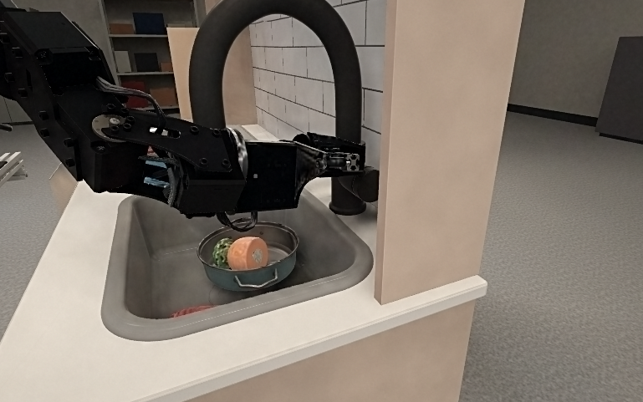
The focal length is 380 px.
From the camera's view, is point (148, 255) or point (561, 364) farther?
point (561, 364)

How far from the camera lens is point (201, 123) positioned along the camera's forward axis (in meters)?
0.28

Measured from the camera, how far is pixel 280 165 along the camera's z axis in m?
0.25

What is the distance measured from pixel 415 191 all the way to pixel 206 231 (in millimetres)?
290

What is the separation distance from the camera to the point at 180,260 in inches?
16.04

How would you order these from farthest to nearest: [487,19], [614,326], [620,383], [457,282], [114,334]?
[614,326] → [620,383] → [457,282] → [114,334] → [487,19]

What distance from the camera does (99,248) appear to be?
11.97 inches

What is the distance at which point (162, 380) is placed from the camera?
0.18 meters

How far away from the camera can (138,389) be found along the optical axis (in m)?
0.18

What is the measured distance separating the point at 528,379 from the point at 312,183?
0.93 m

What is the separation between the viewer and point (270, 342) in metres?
0.20

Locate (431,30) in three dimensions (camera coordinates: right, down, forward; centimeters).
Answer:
(5.2, -8.2, 17.7)

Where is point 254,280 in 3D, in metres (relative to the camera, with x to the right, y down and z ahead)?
(-0.060, 0.072, 0.342)

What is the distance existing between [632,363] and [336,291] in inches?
48.34

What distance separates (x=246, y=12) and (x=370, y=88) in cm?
12.8

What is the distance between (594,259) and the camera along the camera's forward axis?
1522mm

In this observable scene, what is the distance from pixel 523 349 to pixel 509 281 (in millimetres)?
364

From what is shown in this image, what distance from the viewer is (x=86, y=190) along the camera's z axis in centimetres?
42.8

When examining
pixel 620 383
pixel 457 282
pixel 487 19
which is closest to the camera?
pixel 487 19

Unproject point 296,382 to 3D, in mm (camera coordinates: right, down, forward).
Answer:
(-15, 107, 222)

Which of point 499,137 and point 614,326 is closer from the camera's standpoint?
point 499,137

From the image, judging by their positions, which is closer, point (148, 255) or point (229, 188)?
point (229, 188)

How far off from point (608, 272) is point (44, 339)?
177.9 cm
